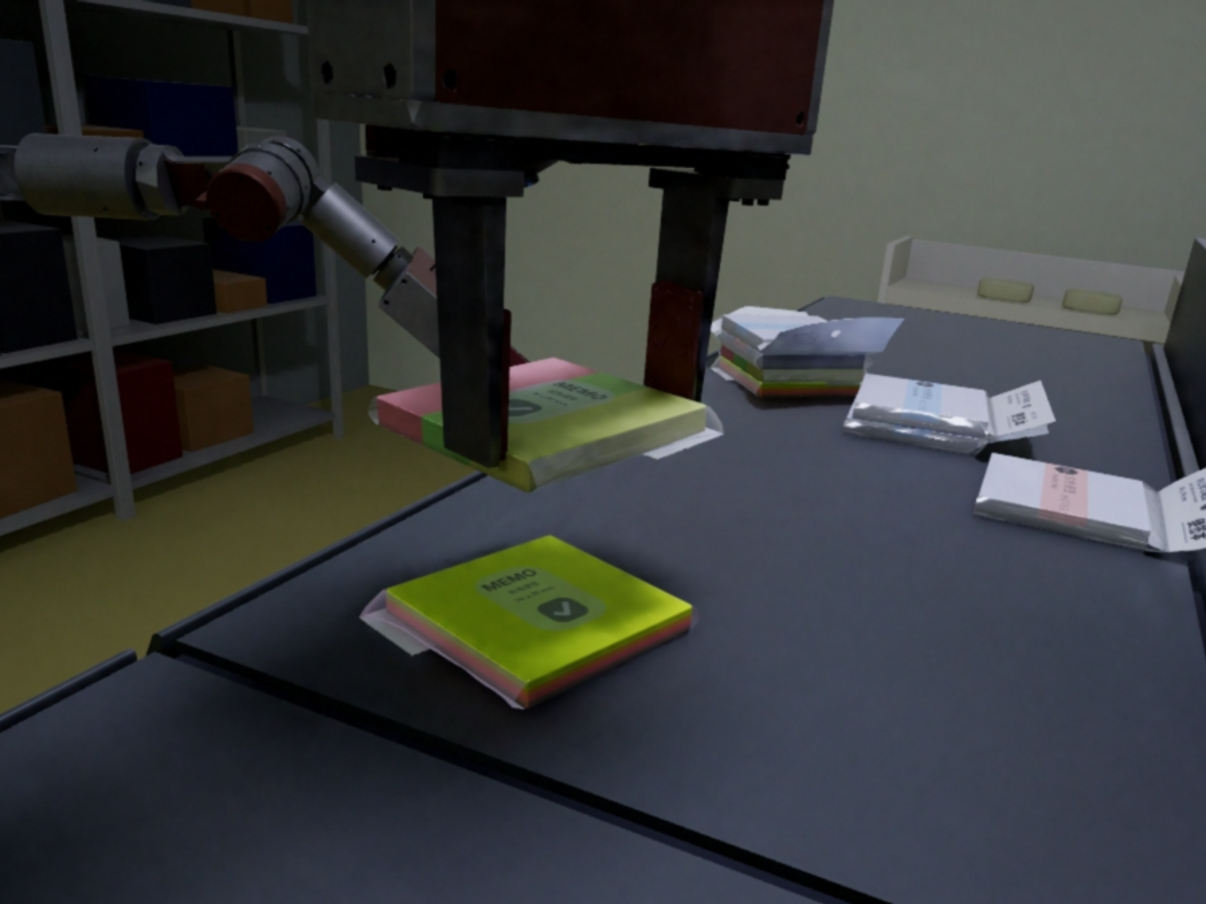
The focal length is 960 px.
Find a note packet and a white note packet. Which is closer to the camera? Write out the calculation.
Note packet: at (797, 362), depth ≈ 64.2 cm
White note packet: at (963, 415), depth ≈ 56.0 cm
Depths: 56.0 < 64.2
Closer: white note packet
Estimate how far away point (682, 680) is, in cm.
31.5
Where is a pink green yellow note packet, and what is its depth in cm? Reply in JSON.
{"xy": [560, 446], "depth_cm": 27.5}
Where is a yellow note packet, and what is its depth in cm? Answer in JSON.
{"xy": [521, 615], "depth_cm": 32.5}
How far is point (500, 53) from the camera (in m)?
0.21
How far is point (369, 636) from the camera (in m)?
0.33
